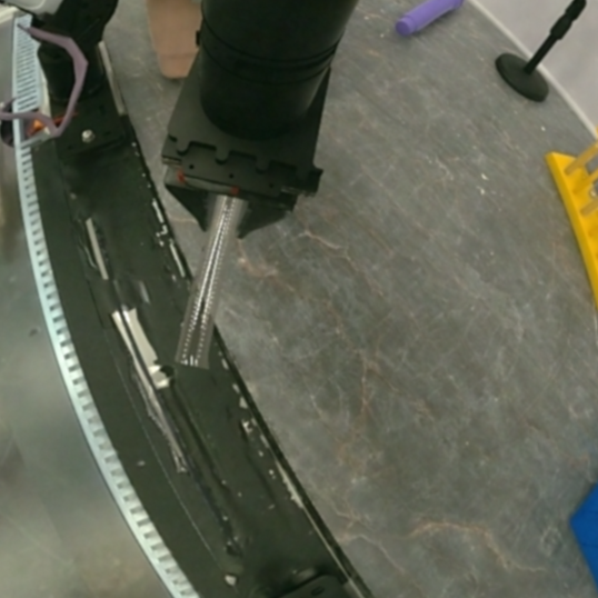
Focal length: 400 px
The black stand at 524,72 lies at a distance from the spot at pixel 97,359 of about 712mm.
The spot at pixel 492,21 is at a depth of 592mm.
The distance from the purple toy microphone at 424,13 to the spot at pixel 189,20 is 390mm.
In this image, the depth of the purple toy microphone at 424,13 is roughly 477mm.
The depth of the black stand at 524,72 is 503mm.
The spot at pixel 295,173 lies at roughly 186mm from the camera.
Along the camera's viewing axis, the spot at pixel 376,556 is 277mm out.
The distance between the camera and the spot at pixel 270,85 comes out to 133mm.
